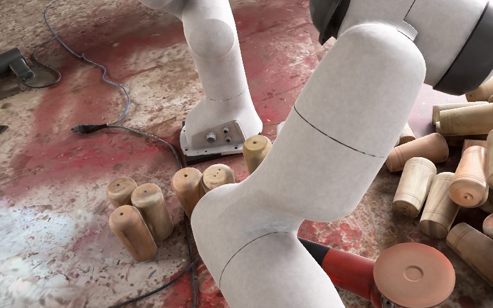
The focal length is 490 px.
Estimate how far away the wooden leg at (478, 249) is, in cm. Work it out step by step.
True span ~ 6.1 cm
Endpoints: (467, 262), (490, 238)
Span in the image = sqrt((490 - 467)**2 + (262 - 238)**2) = 33 px
Depth = focal length * true span / span in the image = 490 * 6.1 / 33 = 90.6 cm
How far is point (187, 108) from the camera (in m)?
1.440
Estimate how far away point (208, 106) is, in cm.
120.3
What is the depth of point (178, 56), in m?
1.671
